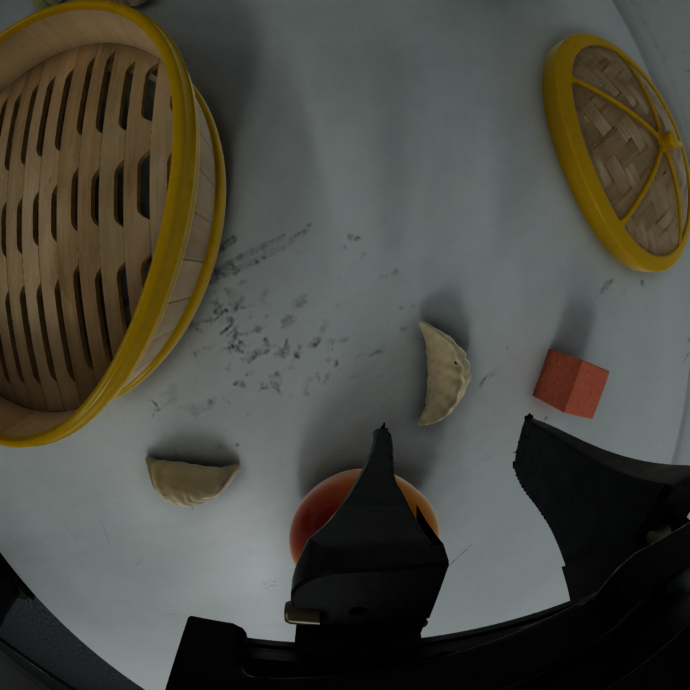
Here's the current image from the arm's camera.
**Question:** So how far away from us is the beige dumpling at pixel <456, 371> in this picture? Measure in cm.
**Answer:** 16.3 cm.

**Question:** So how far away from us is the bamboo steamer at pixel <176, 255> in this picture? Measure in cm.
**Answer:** 10.1 cm.

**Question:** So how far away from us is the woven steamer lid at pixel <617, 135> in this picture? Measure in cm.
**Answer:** 15.0 cm.

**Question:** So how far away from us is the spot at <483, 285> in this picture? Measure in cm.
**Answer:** 18.4 cm.

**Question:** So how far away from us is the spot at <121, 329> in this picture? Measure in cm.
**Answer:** 13.3 cm.

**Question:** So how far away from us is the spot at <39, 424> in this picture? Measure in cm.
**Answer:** 11.7 cm.

